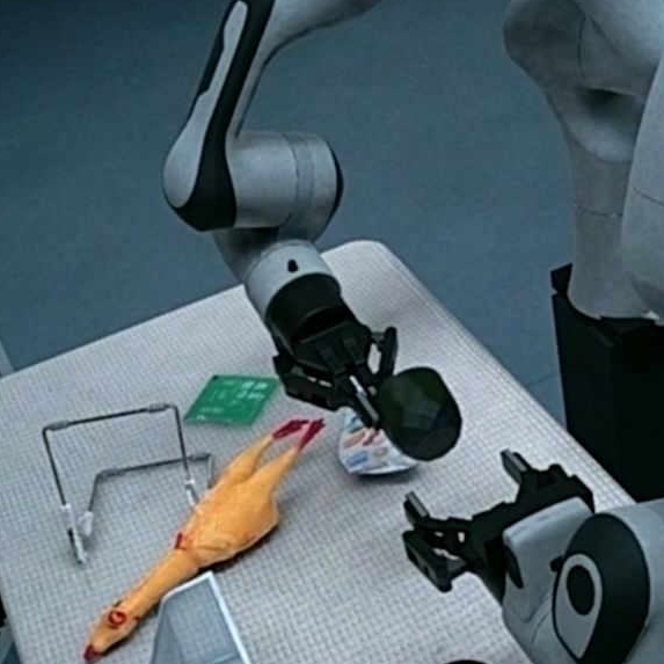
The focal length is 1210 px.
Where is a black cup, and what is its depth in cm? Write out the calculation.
Pixel: (418, 399)
Edges: (394, 374), (444, 456)
Size in pixels = sqrt((444 - 394)**2 + (456 - 374)**2) = 96 px
Actual size ~ 8.9 cm
Distance from the camera = focal length * actual size / size in pixels = 1210 * 8.9 / 96 = 112.2 cm
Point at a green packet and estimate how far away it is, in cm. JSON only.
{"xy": [239, 409], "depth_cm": 148.3}
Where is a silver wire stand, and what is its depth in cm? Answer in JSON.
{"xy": [85, 522], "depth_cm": 131.4}
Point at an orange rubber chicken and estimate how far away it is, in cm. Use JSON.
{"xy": [218, 532], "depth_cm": 124.9}
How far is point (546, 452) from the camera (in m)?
1.328
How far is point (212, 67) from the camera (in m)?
1.129
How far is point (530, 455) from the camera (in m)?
1.328
